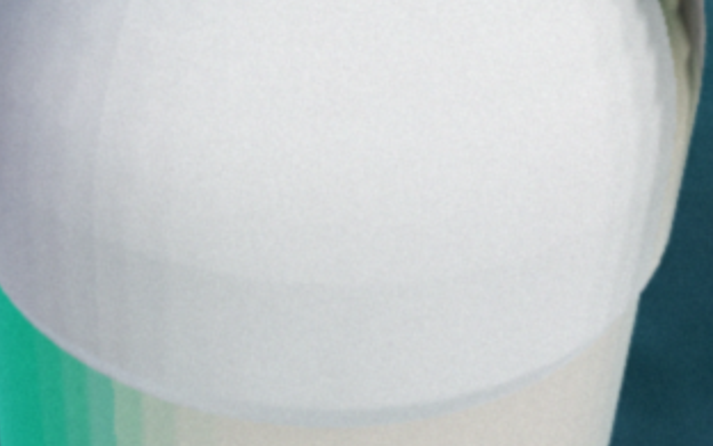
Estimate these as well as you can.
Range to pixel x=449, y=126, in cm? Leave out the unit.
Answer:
7.3
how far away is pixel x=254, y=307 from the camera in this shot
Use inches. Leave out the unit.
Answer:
3.0
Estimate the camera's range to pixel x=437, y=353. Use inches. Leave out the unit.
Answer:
3.1
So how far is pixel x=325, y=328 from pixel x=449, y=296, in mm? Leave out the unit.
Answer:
6
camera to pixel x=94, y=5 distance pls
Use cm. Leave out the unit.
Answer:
7.3
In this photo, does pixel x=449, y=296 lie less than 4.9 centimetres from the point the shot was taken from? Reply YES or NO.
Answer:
NO.
